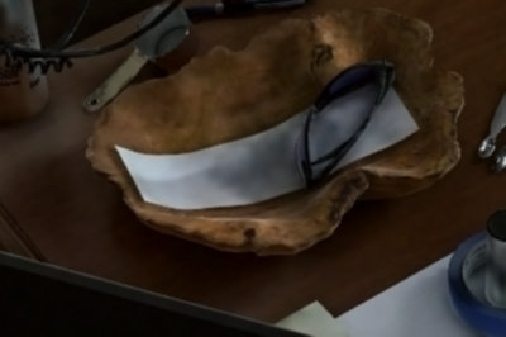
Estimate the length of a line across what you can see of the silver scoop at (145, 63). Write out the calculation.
Real span: about 11.7 cm
Edge pixels: (87, 108), (194, 26)
Apparent span = sqrt((194 - 87)^2 + (108 - 26)^2) = 135 px
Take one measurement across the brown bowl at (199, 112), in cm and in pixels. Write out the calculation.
Real span: about 28.4 cm
Edge pixels: (129, 206), (434, 70)
Apparent span = sqrt((434 - 129)^2 + (206 - 70)^2) = 334 px
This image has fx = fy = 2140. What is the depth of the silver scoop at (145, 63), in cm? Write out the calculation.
Distance from the camera = focal length * real span / apparent span = 2140 * 11.7 / 135 = 185.5 cm
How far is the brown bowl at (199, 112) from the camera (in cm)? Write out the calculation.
Distance from the camera = focal length * real span / apparent span = 2140 * 28.4 / 334 = 182.0 cm
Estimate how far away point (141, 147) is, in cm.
177.7
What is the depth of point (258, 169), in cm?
175.8
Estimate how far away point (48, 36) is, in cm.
255.5
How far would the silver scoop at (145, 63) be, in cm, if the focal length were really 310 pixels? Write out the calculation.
Distance from the camera = focal length * real span / apparent span = 310 * 11.7 / 135 = 26.9 cm
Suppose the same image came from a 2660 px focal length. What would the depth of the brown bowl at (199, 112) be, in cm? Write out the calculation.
Distance from the camera = focal length * real span / apparent span = 2660 * 28.4 / 334 = 226.2 cm
